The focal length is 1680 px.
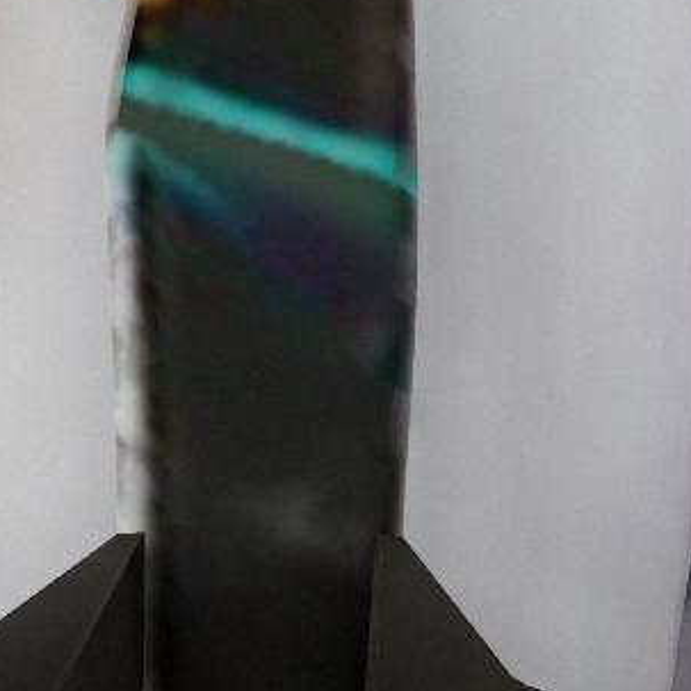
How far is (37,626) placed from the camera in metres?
0.089

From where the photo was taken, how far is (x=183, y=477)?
10.8 cm

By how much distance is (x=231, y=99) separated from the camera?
0.113 meters

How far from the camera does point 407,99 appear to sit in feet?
0.374

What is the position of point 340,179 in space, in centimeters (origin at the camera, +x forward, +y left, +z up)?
(11.2, 0.0, 1.1)

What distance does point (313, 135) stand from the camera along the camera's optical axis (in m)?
0.112

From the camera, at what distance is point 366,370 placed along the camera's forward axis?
0.359 ft

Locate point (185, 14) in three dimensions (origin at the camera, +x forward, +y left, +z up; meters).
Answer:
(0.114, 0.011, 0.022)

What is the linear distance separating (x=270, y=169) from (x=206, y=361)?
0.013m

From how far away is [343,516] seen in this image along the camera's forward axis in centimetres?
10.8

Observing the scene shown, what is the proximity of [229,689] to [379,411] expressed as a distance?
0.020m

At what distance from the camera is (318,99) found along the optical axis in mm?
113

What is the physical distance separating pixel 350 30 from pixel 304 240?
0.014 meters

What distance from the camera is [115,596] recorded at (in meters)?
0.095

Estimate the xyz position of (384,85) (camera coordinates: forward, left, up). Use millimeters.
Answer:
(113, -3, 17)
